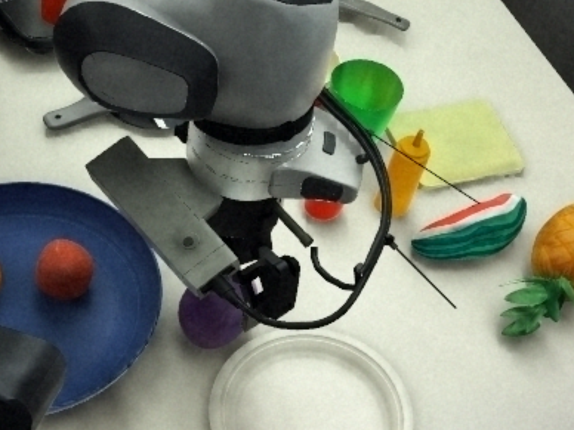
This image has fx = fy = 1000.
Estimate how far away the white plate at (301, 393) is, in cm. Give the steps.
True size ≈ 17.6 cm
Edge pixels: (210, 420), (412, 420)
Size in the image = 412 - 210 = 202 px
Depth = focal length · true size / size in the image = 1000 · 17.6 / 202 = 87.1 cm
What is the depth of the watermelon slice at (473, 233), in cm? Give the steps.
True size ≈ 12.1 cm
Edge pixels: (420, 255), (526, 212)
Size in the image = √((526 - 420)² + (255 - 212)²) = 114 px
Depth = focal length · true size / size in the image = 1000 · 12.1 / 114 = 106.1 cm
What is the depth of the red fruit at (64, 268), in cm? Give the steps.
True size ≈ 5.1 cm
Edge pixels: (51, 295), (77, 243)
Size in the image = √((77 - 51)² + (295 - 243)²) = 58 px
Depth = focal length · true size / size in the image = 1000 · 5.1 / 58 = 87.9 cm
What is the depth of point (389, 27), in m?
1.232
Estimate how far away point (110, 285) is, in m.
0.931
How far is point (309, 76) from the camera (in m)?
0.636
